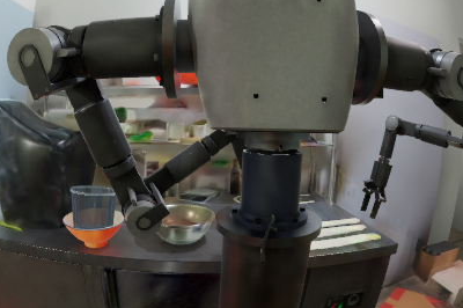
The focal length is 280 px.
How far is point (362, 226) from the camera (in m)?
0.910
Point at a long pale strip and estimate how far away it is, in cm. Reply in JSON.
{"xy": [348, 241], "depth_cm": 79.6}
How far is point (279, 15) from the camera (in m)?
0.333
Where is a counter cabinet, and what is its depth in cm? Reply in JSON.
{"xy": [52, 292], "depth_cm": 76.9}
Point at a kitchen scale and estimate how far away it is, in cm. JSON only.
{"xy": [191, 195], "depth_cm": 139.2}
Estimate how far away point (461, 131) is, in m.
1.488
